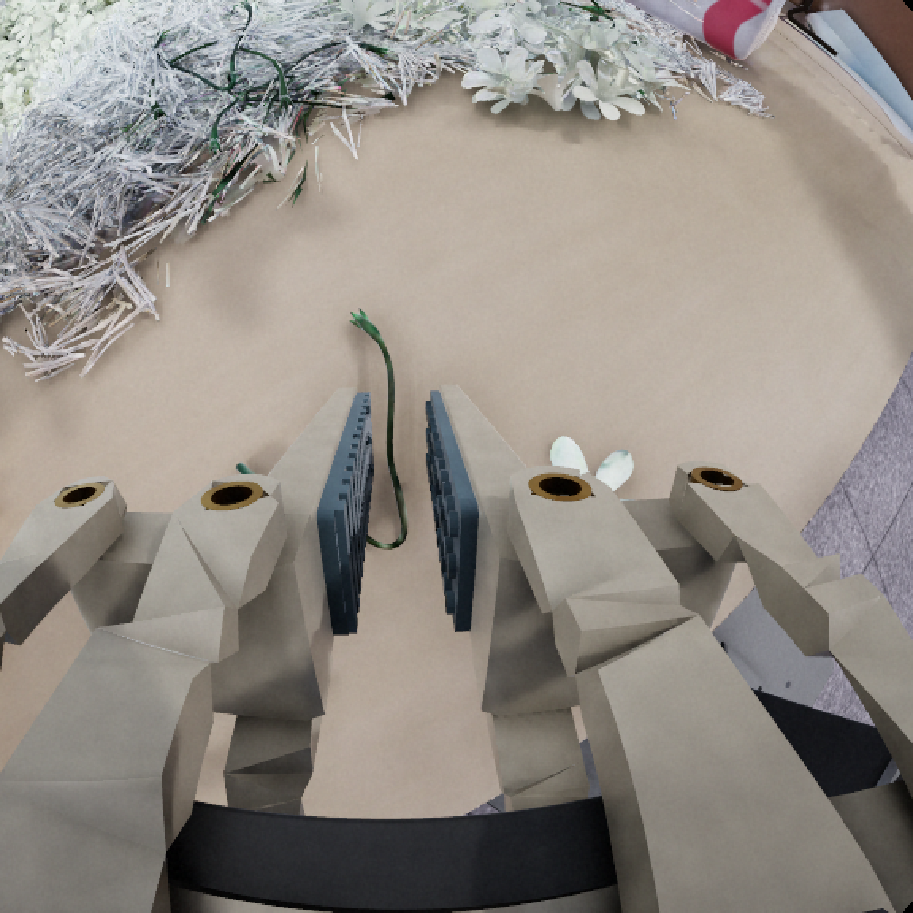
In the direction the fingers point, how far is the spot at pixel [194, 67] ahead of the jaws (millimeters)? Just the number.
96
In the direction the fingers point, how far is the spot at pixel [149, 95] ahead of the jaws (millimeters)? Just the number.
73
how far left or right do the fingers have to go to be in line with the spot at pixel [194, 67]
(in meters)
left 0.089
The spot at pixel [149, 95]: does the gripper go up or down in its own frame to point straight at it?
up
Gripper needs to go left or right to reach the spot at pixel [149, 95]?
left
